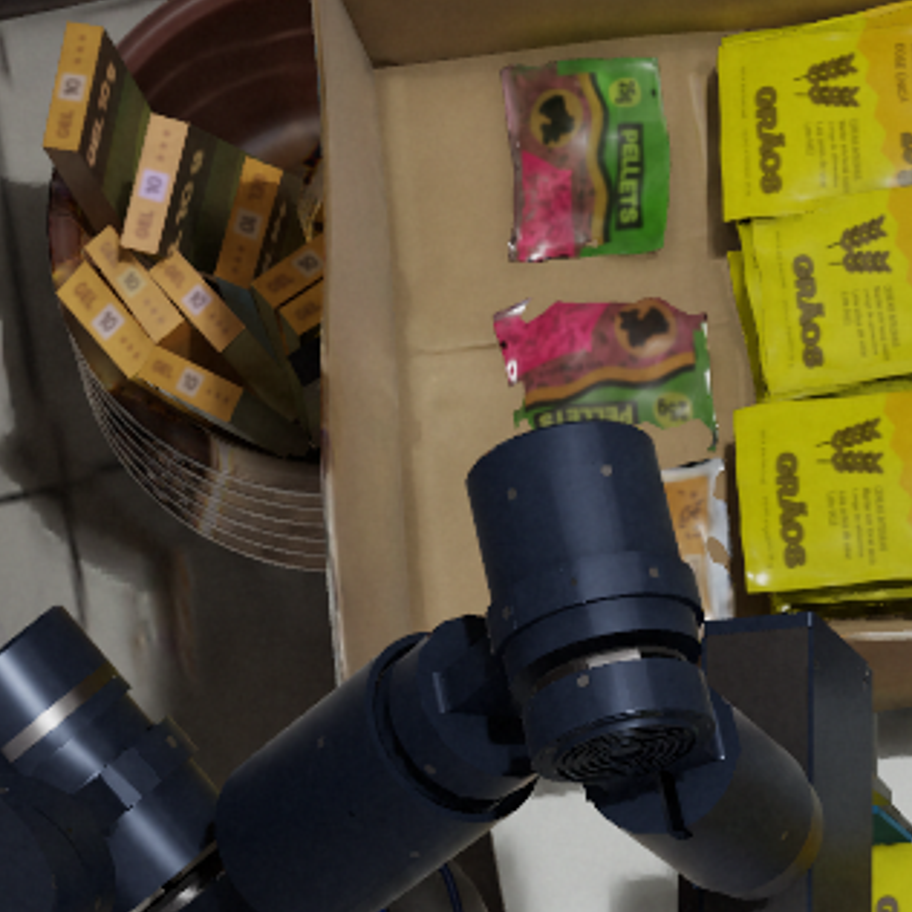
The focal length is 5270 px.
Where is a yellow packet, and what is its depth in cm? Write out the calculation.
Pixel: (858, 503)
Opposite edges: (856, 395), (873, 579)
Size in the image = sqrt((873 - 856)**2 + (579 - 395)**2) = 185 px
Physical size ~ 7.9 cm
Depth = focal length * physical size / size in the image = 5270 * 7.9 / 185 = 225.0 cm
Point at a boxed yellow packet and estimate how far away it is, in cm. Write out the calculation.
Pixel: (867, 295)
Opposite edges: (856, 193), (888, 377)
Size in the image = sqrt((888 - 856)**2 + (377 - 193)**2) = 187 px
Physical size ~ 7.8 cm
Depth = focal length * physical size / size in the image = 5270 * 7.8 / 187 = 219.8 cm
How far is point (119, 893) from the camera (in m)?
1.921
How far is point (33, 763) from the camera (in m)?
1.919
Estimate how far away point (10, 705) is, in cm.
191.9
